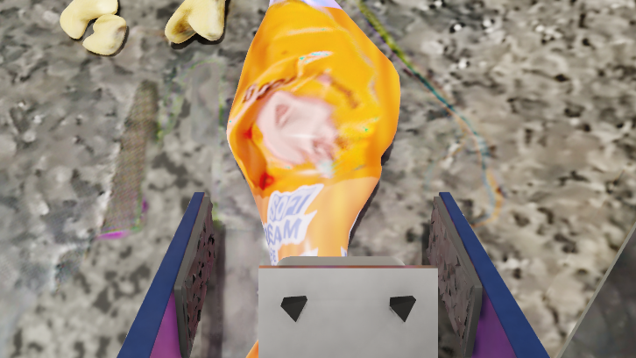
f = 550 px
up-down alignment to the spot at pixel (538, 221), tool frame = down by 1.2 centimetres
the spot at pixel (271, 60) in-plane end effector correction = left by 2.0 centimetres; up by 4.7 centimetres
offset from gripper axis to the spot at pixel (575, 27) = right by 11.5 centimetres; up by 5.4 centimetres
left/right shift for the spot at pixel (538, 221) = right by 8.8 centimetres
